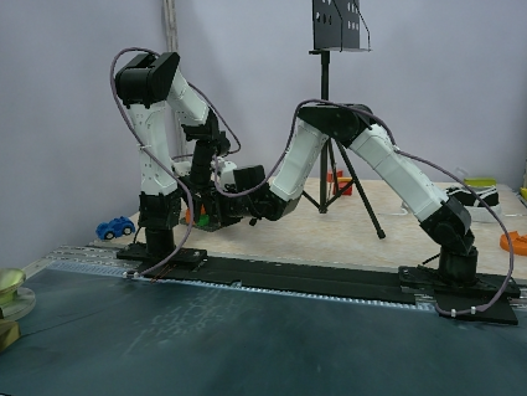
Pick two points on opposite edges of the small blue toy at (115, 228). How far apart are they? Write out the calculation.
Real span ≈ 9.5 cm
Endpoints: (96, 235), (132, 223)
Span in pixels = √((132 - 96)² + (235 - 223)²) = 38 px
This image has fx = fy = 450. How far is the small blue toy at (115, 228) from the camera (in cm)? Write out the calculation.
Depth = focal length · real span / span in pixels = 450 · 9.5 / 38 = 112.5 cm
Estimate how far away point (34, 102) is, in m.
1.051
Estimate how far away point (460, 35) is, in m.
1.407
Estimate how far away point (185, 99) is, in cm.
101.8
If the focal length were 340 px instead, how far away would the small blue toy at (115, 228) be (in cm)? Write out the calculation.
Depth = focal length · real span / span in pixels = 340 · 9.5 / 38 = 85.0 cm
